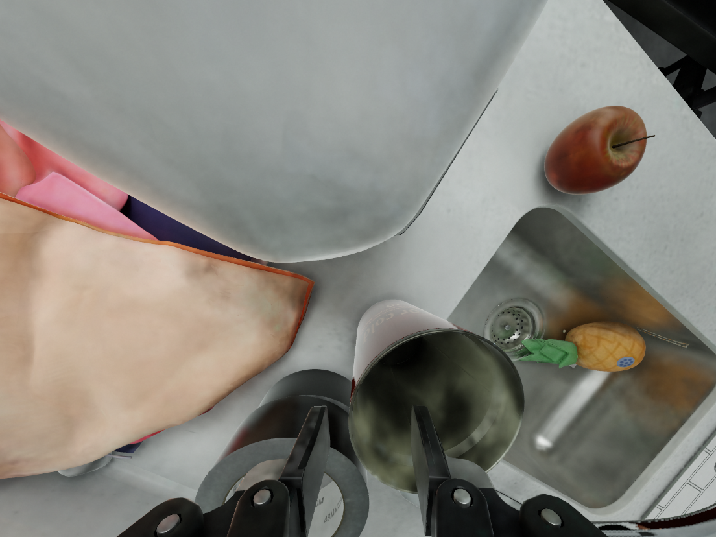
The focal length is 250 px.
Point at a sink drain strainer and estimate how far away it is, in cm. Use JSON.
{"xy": [506, 328], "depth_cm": 46.3}
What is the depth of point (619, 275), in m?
0.312
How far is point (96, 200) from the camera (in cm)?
17.9
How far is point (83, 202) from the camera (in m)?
0.176
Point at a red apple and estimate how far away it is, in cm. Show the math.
Pixel: (607, 141)
Edges: (572, 121), (620, 182)
Size in the image = √((620 - 572)² + (182 - 121)²) = 78 px
Actual size ≈ 6.3 cm
Distance = focal length × actual size / size in the image = 250 × 6.3 / 78 = 20.2 cm
